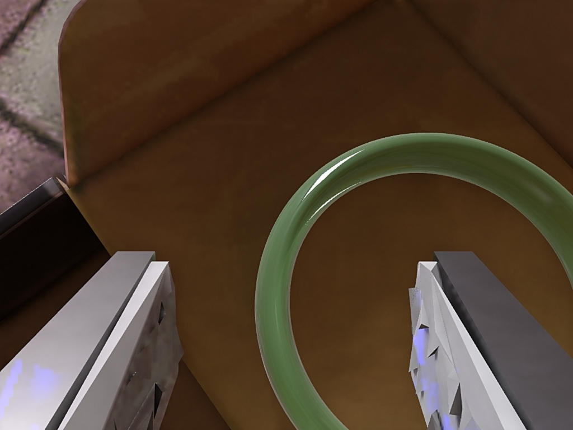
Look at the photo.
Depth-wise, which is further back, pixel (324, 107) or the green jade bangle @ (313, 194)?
Pixel (324, 107).
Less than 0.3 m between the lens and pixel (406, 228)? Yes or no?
Yes.
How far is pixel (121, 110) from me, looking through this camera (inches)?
5.0 in.
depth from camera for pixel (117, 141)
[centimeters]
13.2 cm.
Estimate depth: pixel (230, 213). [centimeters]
13.2 cm.
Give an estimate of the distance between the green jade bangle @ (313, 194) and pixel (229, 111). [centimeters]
3.6 cm.
